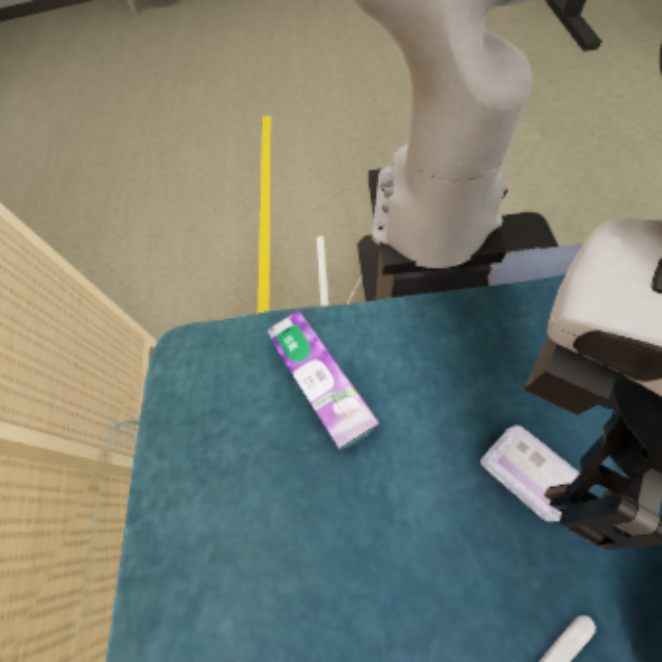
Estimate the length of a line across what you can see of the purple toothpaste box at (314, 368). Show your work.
Real size: about 18.3 cm
Opposite edges: (282, 320), (362, 439)
Apparent size = sqrt((362 - 282)^2 + (439 - 320)^2) = 143 px
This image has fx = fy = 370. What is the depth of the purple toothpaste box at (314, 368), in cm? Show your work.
Distance from the camera = focal length * real size / apparent size = 370 * 18.3 / 143 = 47.3 cm
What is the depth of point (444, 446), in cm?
43.2
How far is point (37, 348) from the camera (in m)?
0.866
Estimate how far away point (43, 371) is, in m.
0.871
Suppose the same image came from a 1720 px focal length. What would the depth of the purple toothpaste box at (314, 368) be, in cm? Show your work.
Distance from the camera = focal length * real size / apparent size = 1720 * 18.3 / 143 = 220.1 cm
